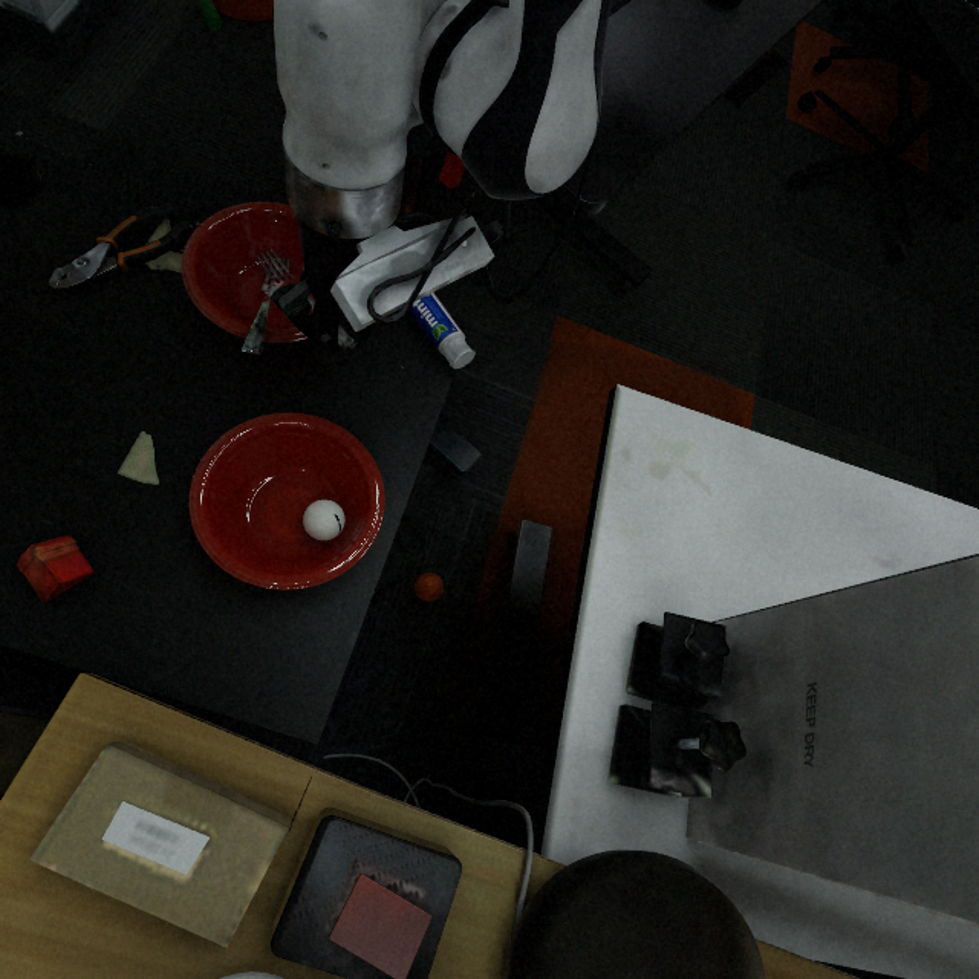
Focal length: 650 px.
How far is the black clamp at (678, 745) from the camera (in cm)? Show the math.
Real size ~ 10.3 cm
Opposite edges: (669, 796), (686, 709)
Apparent size = sqrt((686 - 669)**2 + (796 - 709)**2) = 89 px
Distance = focal length * real size / apparent size = 650 * 10.3 / 89 = 75.2 cm
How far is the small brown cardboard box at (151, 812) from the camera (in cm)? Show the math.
Real size ~ 15.2 cm
Opposite edges: (81, 781), (268, 864)
Apparent size = sqrt((268 - 81)**2 + (864 - 781)**2) = 205 px
Distance = focal length * real size / apparent size = 650 * 15.2 / 205 = 48.2 cm
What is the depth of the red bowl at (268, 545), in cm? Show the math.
Real size ~ 17.5 cm
Opposite edges: (189, 501), (385, 501)
Apparent size = 385 - 189 = 196 px
Distance = focal length * real size / apparent size = 650 * 17.5 / 196 = 58.0 cm
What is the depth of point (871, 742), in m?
0.54
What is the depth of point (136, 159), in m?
1.60
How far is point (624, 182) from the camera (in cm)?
67.4
